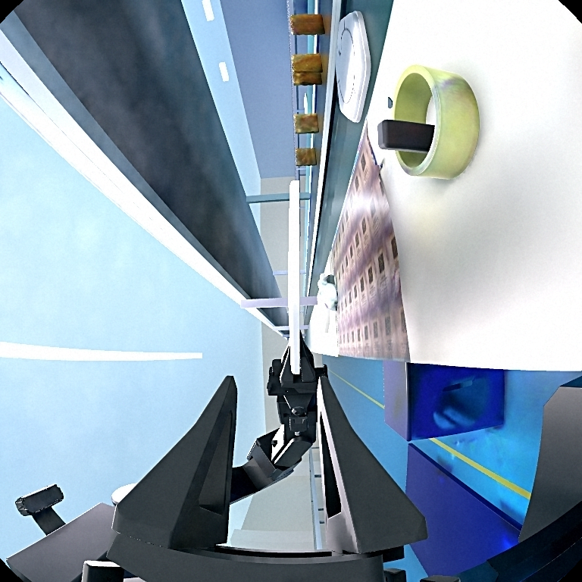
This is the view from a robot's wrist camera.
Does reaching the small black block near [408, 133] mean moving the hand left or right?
Pretty sure it's right.
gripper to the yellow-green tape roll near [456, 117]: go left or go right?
Right.
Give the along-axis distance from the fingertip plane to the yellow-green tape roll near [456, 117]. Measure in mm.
Looks like 97 mm.
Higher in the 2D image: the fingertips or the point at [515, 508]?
In the 2D image, the fingertips appear higher than the point at [515, 508].
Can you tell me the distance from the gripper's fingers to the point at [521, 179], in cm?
That's about 16.8 cm.
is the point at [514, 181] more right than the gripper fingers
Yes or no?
yes
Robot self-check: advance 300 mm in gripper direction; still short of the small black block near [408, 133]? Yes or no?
no
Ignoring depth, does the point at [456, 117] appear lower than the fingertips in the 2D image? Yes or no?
No.
